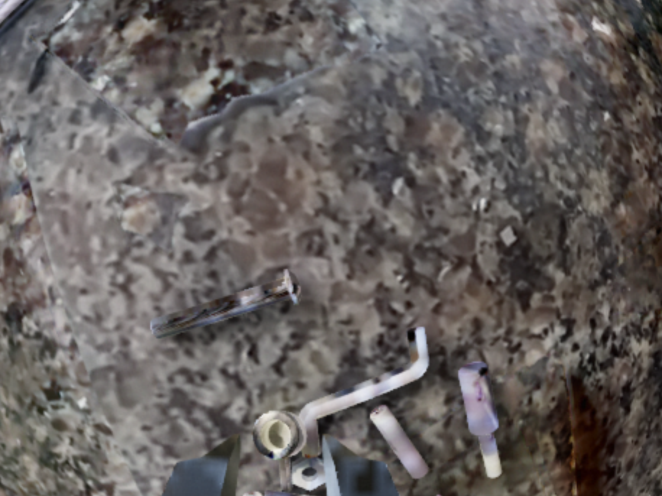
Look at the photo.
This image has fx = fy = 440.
The estimated distance from the loose socket near column 275, row 434 to the point at column 243, row 431 is 0.5 inches.
Checking the point at column 107, row 472 against the point at column 596, row 25, the farther from the camera turns out to be the point at column 596, row 25.
In camera coordinates, the point at column 408, row 456 has a depth of 5.5 inches.
The loose socket near column 275, row 434 is at a depth of 5.4 inches.
Checking the point at column 622, row 347 against the point at column 109, row 314, the one with less depth is the point at column 109, row 314.
The point at column 243, row 431 lies at roughly 5.6 inches from the camera.
Looking through the camera, the point at column 457, row 3 is about 5.9 inches away.
